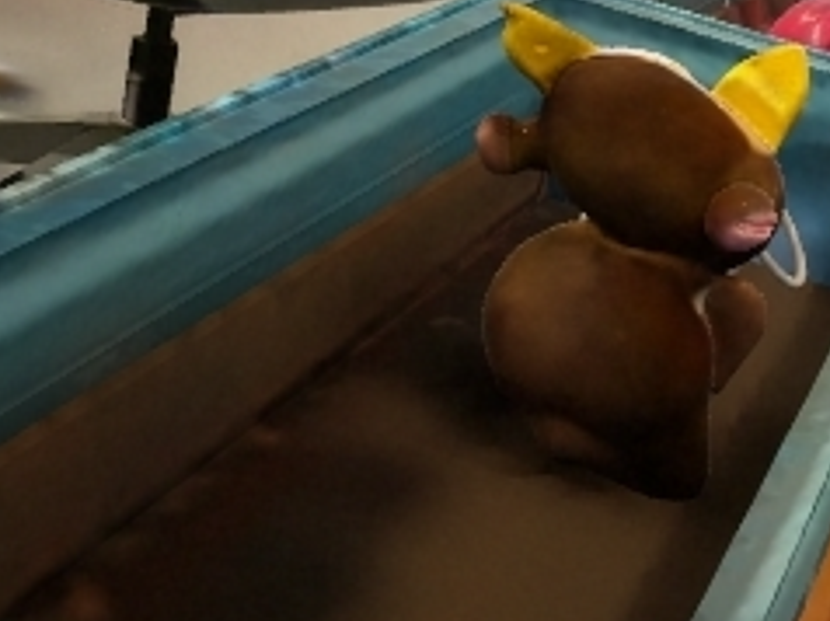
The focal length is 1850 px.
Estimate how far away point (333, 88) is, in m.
0.284
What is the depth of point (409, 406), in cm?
27.9
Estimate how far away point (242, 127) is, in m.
0.257
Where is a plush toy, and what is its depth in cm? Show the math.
Pixel: (608, 287)
Edges: (600, 474), (662, 56)
Apparent span = √((662 - 600)² + (474 - 56)²) = 423 px
True span ≈ 6.1 cm
Distance = focal length × true span / apparent span = 1850 × 6.1 / 423 = 26.7 cm
